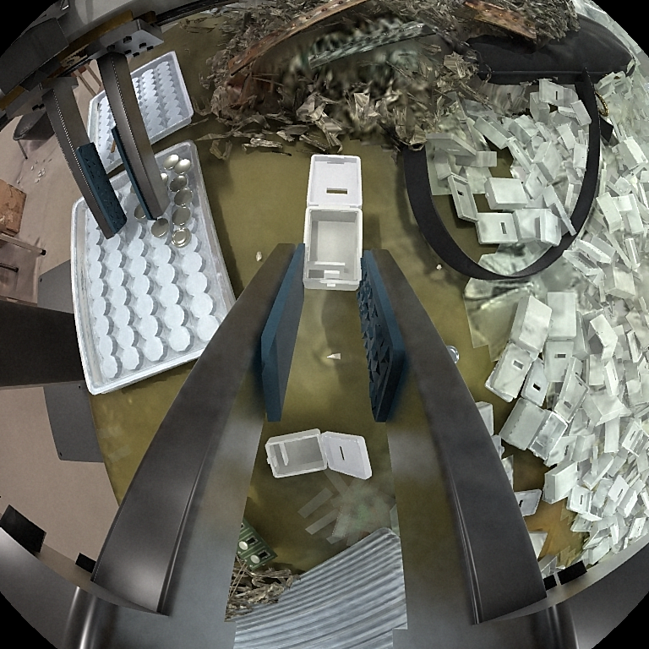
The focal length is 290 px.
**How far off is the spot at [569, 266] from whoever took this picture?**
Approximately 5.3 inches.

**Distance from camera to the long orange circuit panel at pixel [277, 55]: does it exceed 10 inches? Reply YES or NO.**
NO.

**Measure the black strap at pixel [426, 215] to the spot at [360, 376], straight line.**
Approximately 3.5 inches.

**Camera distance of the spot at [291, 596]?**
Approximately 4.3 inches.

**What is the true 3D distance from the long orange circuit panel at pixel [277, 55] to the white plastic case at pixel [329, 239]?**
Approximately 5.3 inches.

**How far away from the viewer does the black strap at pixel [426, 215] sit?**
Approximately 5.2 inches.

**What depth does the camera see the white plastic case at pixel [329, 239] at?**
Approximately 3.9 inches.

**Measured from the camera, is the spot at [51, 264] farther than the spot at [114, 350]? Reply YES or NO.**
YES.

